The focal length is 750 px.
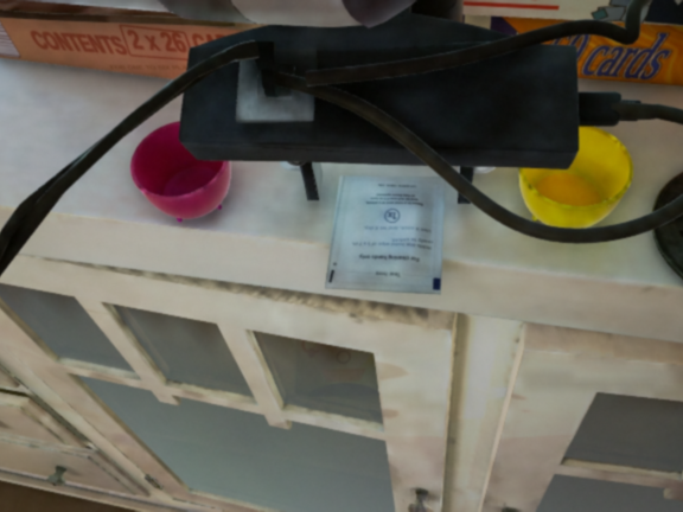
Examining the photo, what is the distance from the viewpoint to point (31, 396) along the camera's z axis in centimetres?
94.7

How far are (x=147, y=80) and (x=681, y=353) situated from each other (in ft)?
1.319

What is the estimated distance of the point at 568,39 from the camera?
459 millimetres

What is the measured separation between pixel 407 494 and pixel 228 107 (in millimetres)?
750

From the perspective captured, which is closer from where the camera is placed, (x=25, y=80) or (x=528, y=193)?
(x=528, y=193)

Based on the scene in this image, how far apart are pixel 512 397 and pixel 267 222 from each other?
0.839ft

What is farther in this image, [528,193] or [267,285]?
[267,285]

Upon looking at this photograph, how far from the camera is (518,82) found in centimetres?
24.8

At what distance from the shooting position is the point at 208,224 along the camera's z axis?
451 mm

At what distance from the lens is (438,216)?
0.437m

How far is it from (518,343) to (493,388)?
95 mm

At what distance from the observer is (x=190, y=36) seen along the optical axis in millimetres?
476

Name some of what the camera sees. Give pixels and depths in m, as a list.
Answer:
- wipe packet (380, 240): 0.428 m

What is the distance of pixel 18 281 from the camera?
0.633 metres

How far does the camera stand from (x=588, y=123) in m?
0.254

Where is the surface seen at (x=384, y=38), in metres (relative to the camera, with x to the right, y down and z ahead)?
(0.015, -0.075, 0.261)

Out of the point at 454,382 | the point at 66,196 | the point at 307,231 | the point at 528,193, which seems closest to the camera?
the point at 528,193

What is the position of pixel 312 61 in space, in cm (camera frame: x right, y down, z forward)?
(-1.0, -6.7, 25.9)
